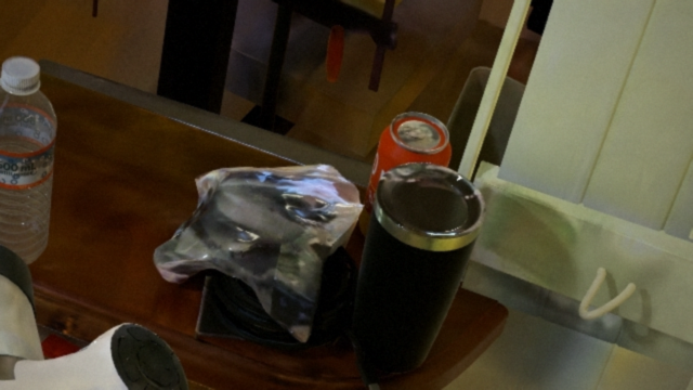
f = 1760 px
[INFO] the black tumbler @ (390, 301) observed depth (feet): 4.7
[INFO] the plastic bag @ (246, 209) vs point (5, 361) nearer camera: point (5, 361)
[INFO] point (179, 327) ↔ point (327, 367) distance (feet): 0.4
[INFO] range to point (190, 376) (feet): 4.9
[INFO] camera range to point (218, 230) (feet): 4.8
